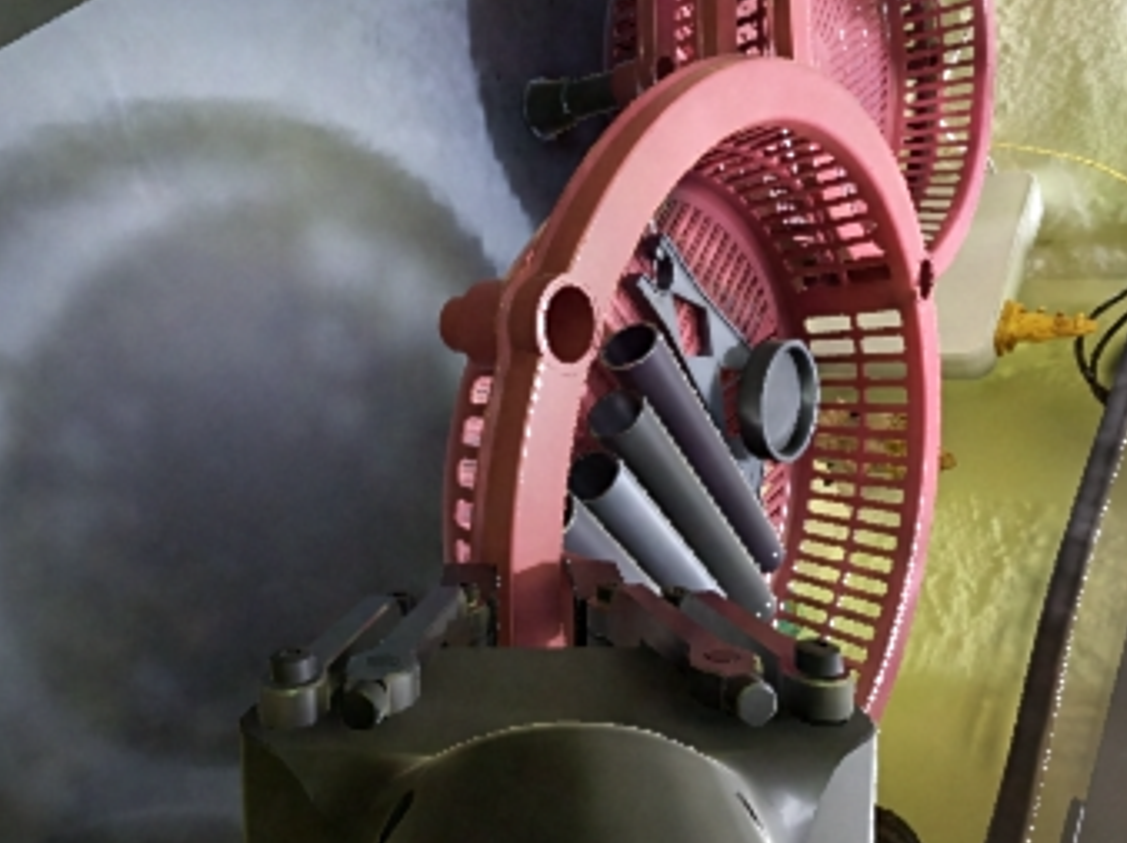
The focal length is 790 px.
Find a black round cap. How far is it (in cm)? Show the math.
Pixel: (775, 394)
Edges: (778, 339), (778, 463)
Size in the image = 463 − 339 = 124 px
True size ≈ 5.4 cm
Depth = focal length × true size ÷ size in the image = 790 × 5.4 ÷ 124 = 34.4 cm
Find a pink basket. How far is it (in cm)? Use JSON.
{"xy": [618, 201], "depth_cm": 21.0}
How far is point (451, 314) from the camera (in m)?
0.221
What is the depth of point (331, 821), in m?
0.101
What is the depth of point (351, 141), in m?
0.423
